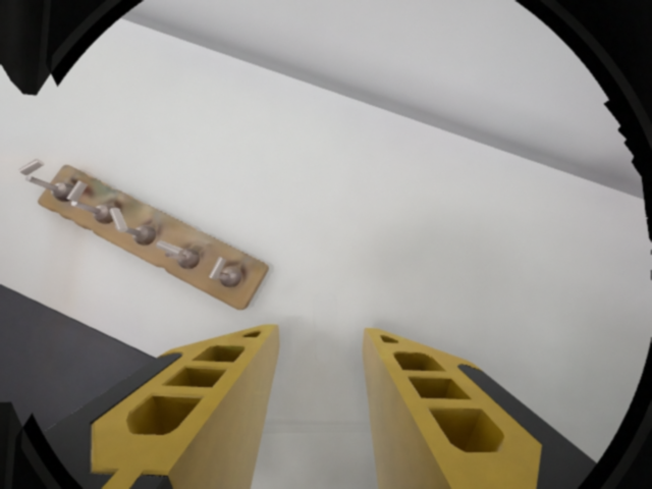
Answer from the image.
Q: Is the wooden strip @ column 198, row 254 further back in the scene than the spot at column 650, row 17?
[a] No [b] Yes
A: [b] Yes
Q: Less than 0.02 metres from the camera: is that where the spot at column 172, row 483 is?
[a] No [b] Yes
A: [a] No
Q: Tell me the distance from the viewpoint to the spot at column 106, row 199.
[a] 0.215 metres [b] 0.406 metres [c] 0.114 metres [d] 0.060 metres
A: [c] 0.114 metres
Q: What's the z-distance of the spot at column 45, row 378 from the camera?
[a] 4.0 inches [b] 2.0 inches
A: [a] 4.0 inches
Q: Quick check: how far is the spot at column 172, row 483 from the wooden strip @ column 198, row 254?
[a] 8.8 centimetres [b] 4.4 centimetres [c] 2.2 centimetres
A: [a] 8.8 centimetres
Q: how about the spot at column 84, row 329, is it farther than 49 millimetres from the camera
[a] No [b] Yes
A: [b] Yes
